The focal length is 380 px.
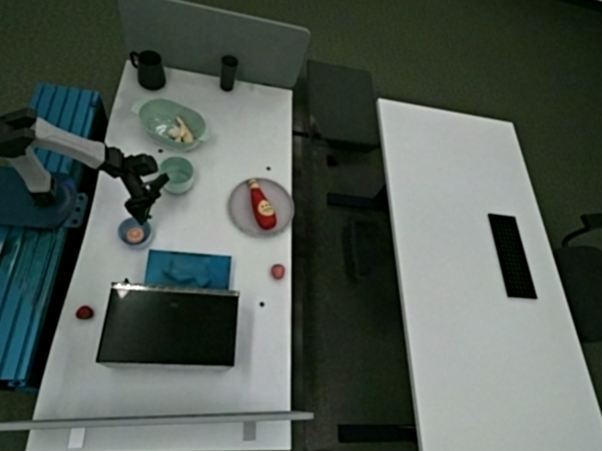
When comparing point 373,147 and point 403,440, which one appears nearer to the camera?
point 403,440

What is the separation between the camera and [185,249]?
1395 mm

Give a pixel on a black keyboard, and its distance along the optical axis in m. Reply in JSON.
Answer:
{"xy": [509, 242], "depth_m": 1.590}

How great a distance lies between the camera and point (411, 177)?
162.8cm

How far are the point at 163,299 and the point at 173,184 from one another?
1.572 feet

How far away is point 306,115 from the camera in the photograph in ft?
8.546

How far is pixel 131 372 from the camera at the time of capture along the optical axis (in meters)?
1.180

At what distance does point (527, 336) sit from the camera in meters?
1.443

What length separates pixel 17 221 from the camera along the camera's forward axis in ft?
3.952

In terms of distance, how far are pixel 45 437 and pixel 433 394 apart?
3.858 ft

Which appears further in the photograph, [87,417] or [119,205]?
[119,205]

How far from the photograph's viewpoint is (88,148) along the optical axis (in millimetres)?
1058

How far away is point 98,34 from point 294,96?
4.314ft

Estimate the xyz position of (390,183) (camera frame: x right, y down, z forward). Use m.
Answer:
(0.364, -0.169, 1.584)

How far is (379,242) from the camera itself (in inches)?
91.49

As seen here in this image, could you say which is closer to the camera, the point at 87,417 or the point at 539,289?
the point at 87,417

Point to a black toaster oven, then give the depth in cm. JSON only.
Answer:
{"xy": [182, 309], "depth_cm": 110.3}

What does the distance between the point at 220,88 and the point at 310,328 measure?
49.44 inches

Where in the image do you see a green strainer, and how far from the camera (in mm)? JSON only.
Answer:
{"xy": [152, 106], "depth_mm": 1540}

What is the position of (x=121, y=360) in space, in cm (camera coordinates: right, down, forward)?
(-48.3, 36.1, 100.6)
